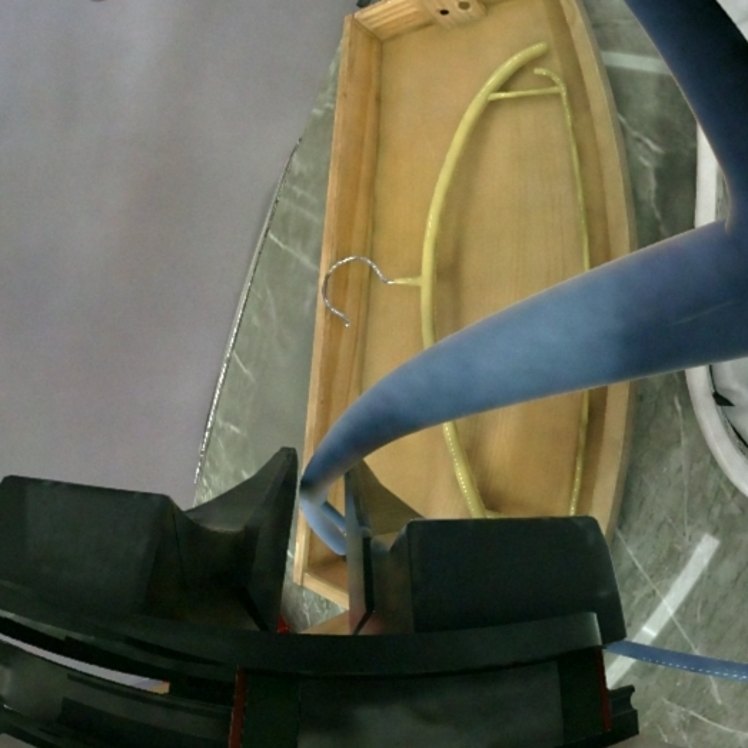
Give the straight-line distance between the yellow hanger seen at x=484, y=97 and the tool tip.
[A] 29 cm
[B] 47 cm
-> A
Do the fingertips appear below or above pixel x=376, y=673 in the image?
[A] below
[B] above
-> B
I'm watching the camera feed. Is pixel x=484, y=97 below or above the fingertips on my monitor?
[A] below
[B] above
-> B
